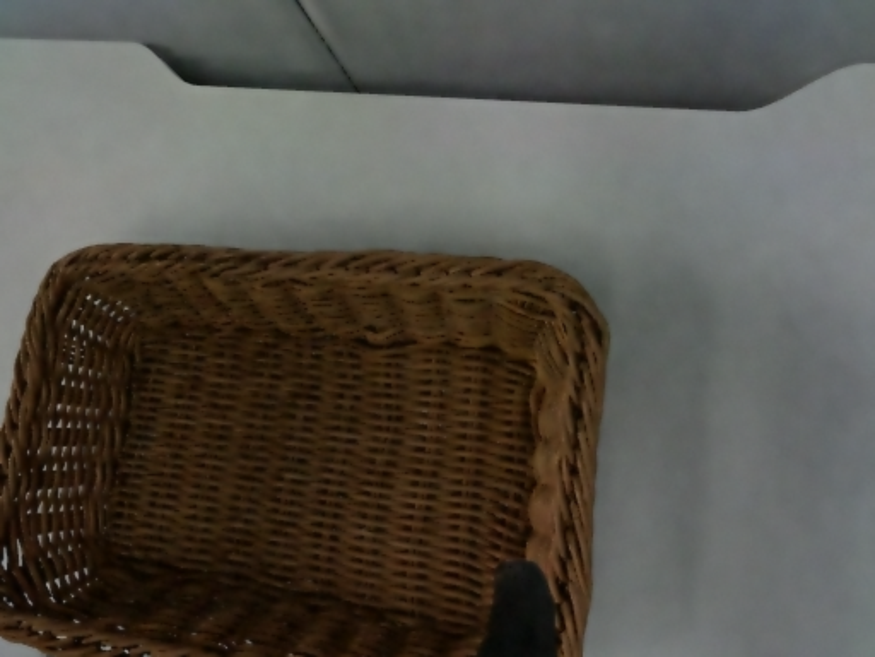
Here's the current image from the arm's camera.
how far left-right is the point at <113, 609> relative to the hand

Approximately 21 cm to the left.

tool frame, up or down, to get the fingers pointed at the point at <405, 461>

For pointing at the point at <405, 461>, the required vertical shift in the gripper's own frame is down.

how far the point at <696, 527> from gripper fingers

The fingertips are 23 cm from the point at <696, 527>.

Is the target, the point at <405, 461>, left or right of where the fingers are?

Left, judging by the image.

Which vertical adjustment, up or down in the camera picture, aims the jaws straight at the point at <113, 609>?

Down.

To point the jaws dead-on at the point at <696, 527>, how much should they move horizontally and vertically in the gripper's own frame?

Aligning the claw with the point at <696, 527> in the tool frame takes 7 cm to the right and 10 cm down.

